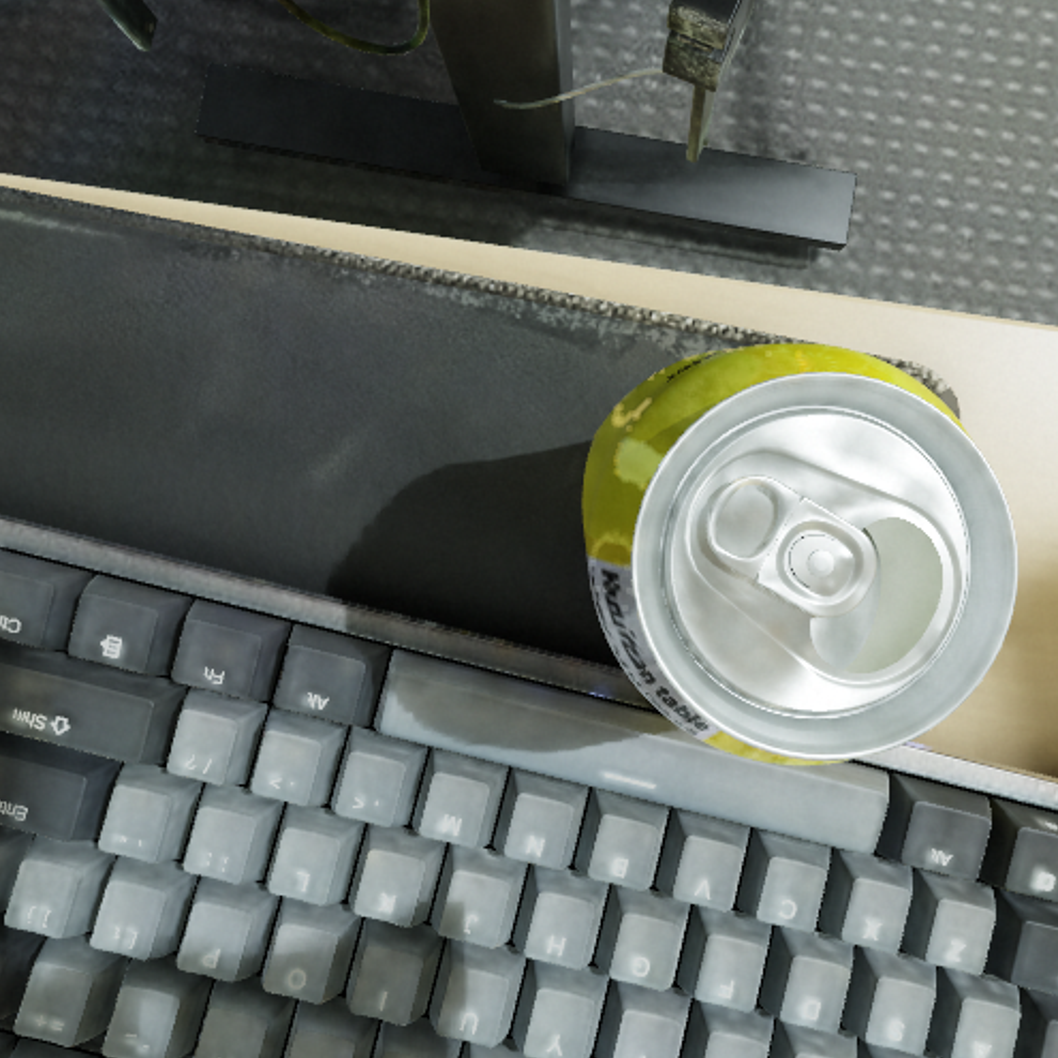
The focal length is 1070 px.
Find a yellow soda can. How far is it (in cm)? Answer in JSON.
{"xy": [804, 601], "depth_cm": 15.0}
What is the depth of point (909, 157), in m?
1.064
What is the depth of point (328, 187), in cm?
106.1
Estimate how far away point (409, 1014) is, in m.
0.228
